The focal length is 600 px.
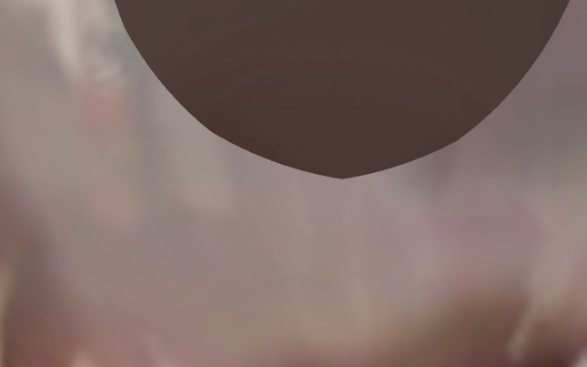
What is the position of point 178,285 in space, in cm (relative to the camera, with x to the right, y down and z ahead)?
(-0.4, 0.4, 2.1)

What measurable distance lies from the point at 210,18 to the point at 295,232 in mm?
85

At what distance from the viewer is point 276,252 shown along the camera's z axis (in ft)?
0.07

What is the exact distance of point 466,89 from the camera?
0.10m

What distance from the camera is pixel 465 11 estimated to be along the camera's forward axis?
94 millimetres

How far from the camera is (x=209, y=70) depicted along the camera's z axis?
0.342 feet

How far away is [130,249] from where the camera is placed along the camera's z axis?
0.81 inches

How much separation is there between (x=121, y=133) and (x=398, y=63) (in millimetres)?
92

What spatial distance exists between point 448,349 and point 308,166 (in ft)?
0.34

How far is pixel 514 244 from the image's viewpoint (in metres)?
0.02

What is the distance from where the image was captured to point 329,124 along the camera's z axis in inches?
4.62

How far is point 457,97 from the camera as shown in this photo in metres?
0.10

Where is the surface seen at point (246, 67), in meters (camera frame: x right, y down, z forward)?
(-0.008, -0.020, 0.107)

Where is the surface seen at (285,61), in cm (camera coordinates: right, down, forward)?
(-0.1, -2.2, 10.8)

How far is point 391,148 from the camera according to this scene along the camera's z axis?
4.65 inches
